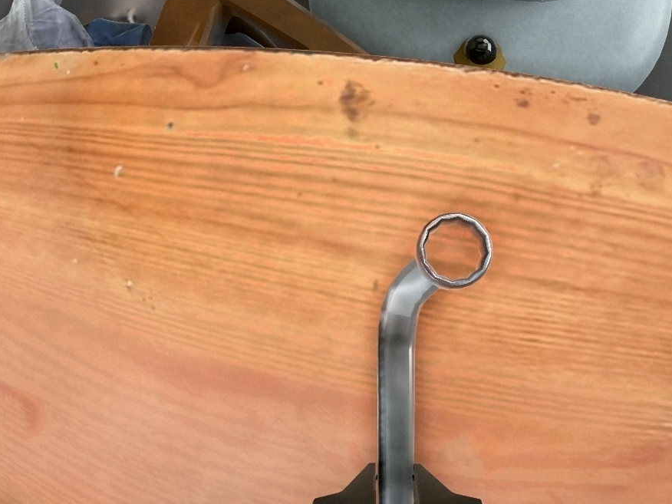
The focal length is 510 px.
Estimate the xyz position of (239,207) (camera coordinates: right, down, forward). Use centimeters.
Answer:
(-2.9, -1.3, 15.0)

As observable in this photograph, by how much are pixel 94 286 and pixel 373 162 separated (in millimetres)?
106

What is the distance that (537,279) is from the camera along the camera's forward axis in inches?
5.08

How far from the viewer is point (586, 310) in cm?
12.6

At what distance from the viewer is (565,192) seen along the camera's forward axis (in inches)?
5.00

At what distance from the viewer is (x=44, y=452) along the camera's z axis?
0.569 feet

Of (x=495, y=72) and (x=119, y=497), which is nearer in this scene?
(x=495, y=72)

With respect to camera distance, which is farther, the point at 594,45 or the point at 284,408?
the point at 594,45

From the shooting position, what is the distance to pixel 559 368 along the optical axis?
0.418 feet

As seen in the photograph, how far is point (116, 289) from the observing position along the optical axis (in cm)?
16.2

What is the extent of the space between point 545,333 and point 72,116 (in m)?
0.177

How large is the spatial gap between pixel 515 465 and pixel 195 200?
125mm

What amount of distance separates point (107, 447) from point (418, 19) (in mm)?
601

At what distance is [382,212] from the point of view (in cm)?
14.0

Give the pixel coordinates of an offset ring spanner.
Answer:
(398,311)

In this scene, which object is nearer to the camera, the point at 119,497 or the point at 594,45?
the point at 119,497

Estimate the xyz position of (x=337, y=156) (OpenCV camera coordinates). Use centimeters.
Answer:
(0.0, -2.7, 14.3)

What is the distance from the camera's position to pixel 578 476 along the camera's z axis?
0.126 meters
